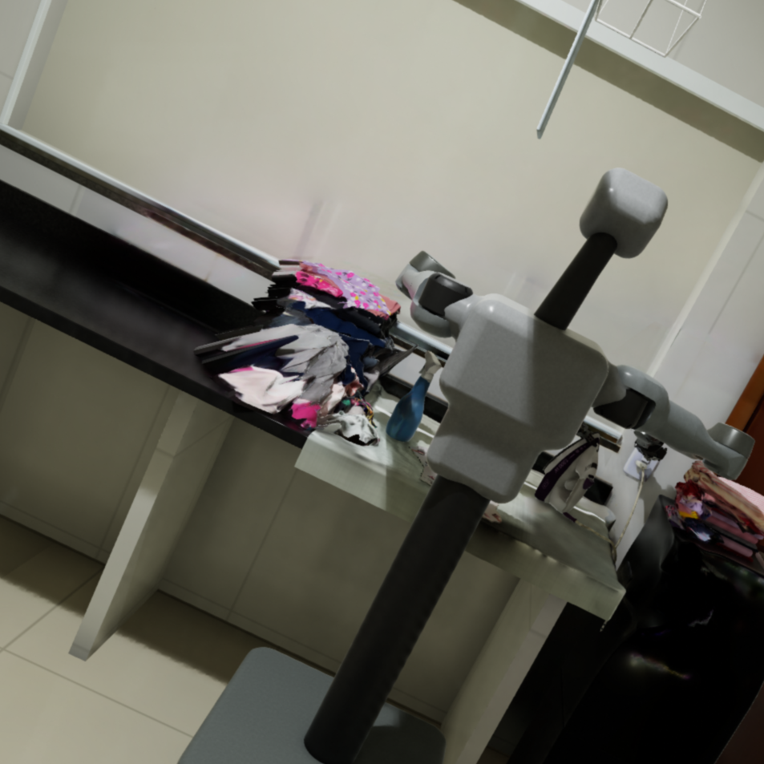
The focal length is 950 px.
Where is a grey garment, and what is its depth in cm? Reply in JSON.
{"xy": [326, 354], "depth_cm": 235.2}
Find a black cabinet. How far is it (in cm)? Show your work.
Pixel: (617, 692)
Opposite edges: (558, 672), (715, 762)
Span in the image = √((715 - 558)² + (762 - 672)²) = 181 px
True span ≈ 49.4 cm
Distance = focal length · true span / span in the image = 950 · 49.4 / 181 = 259.3 cm
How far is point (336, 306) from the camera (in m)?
2.582
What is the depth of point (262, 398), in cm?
225.5
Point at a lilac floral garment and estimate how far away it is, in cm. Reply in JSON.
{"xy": [363, 298], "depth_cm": 260.3}
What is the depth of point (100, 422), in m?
2.902
